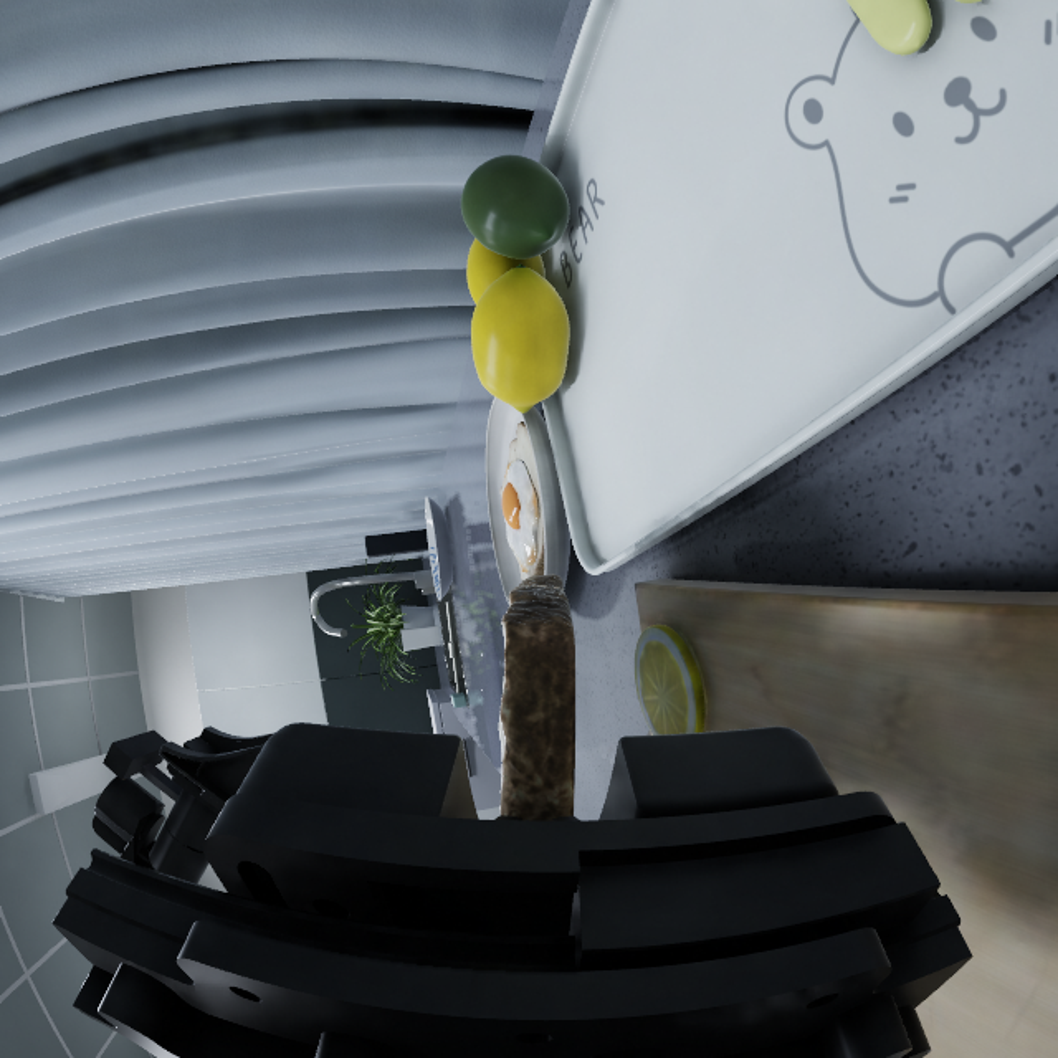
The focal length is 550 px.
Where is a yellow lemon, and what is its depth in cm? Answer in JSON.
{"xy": [508, 344], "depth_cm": 30.4}
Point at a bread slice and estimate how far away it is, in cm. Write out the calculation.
Position in the image: (538, 714)
Edges: (501, 697), (574, 697)
Apparent size = 574 - 501 = 73 px
Real size ≈ 1.8 cm
Depth = focal length · real size / apparent size = 550 · 1.8 / 73 = 13.6 cm
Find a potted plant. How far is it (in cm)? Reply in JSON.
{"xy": [392, 625], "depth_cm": 204.4}
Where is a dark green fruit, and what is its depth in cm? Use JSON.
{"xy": [506, 204], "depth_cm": 27.4}
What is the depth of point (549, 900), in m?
0.038
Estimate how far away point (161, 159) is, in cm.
31.0
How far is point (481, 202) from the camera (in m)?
0.279
